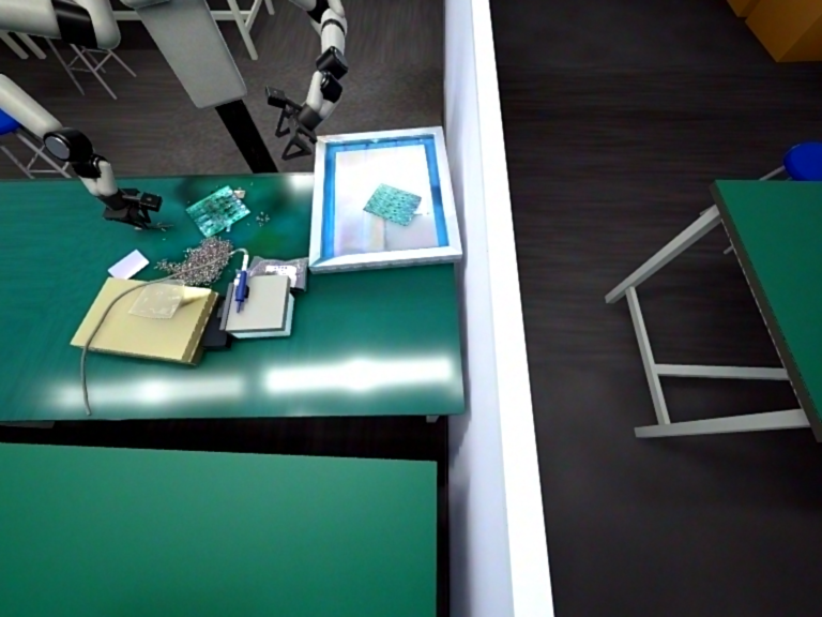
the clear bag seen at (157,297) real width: 113 mm
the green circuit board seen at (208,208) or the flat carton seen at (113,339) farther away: the green circuit board
